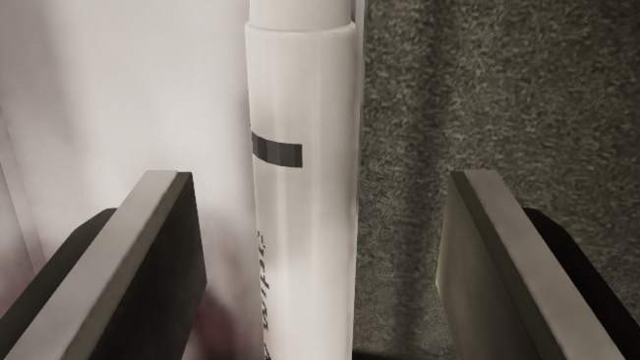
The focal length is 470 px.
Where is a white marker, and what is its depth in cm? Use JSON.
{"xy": [295, 98], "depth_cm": 5.9}
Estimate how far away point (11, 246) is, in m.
0.095
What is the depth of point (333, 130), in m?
0.063
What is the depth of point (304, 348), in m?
0.076
